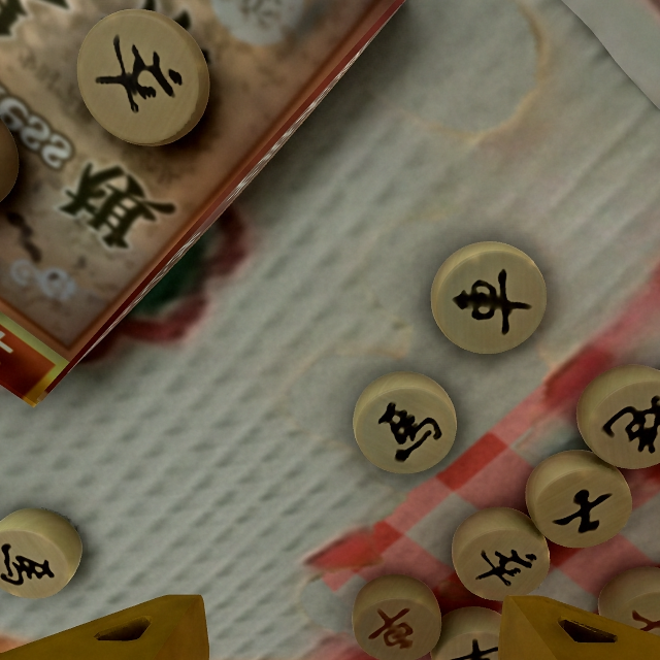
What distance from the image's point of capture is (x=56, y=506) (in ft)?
0.586

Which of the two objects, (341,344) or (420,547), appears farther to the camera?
(420,547)

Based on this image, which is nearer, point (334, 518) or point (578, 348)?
point (578, 348)

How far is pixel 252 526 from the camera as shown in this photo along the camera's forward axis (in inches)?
7.04

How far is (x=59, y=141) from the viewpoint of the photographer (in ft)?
0.460

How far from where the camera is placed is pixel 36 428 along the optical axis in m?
0.169

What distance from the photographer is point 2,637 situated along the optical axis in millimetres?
198

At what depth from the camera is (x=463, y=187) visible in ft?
0.465

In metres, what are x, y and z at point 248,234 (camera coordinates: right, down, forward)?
(-0.020, -0.023, 0.147)

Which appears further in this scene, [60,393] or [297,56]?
[60,393]

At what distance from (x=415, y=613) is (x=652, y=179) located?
131 millimetres

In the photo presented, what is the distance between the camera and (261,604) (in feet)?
0.621

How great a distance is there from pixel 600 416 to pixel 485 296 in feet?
0.143

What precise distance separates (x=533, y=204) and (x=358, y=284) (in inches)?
1.78

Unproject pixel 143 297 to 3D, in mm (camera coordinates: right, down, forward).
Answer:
(-47, -8, 154)

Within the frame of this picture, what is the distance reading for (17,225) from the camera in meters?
0.147

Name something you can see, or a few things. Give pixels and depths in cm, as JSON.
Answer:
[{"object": "black advisor", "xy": [586, 484], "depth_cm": 15.7}, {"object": "black horse", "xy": [389, 411], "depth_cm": 15.2}, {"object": "black soldier", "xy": [484, 560], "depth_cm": 16.7}, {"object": "red chariot", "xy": [388, 612], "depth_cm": 17.5}, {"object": "black chariot", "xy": [480, 276], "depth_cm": 13.8}]
